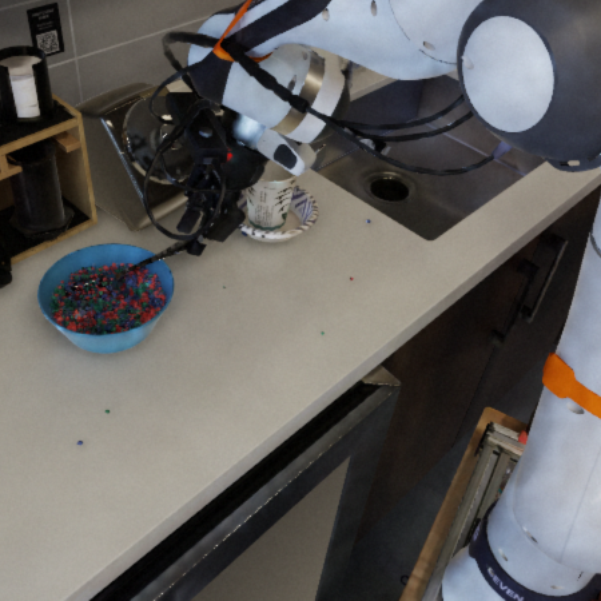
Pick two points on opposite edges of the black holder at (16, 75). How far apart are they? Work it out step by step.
Real span ≈ 10.9 cm
Opposite edges: (19, 45), (30, 125)
Apparent span = √((30 - 19)² + (125 - 45)²) = 81 px
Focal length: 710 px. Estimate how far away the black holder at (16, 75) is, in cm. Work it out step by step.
Depth = focal length × real span / apparent span = 710 × 10.9 / 81 = 95.5 cm
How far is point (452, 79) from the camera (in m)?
1.628
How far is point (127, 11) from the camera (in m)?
1.117
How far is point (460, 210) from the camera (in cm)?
149.9
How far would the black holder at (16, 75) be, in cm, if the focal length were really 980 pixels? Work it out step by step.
Depth = focal length × real span / apparent span = 980 × 10.9 / 81 = 131.9 cm
